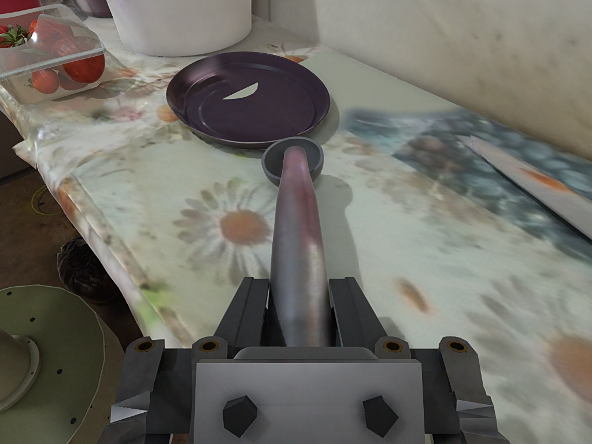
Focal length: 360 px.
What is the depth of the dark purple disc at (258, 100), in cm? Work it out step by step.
Actual span ≈ 15.1 cm
Edges: (167, 100), (330, 100)
Apparent span = 330 − 167 = 163 px
Depth = focal length × actual span ÷ apparent span = 360 × 15.1 ÷ 163 = 33.3 cm
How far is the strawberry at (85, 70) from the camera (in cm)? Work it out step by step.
Actual span ≈ 2.4 cm
Edges: (83, 59), (89, 83)
Apparent span = √((89 − 83)² + (83 − 59)²) = 25 px
Depth = focal length × actual span ÷ apparent span = 360 × 2.4 ÷ 25 = 34.6 cm
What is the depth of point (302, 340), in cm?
14.0
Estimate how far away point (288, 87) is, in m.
0.364
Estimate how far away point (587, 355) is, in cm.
18.1
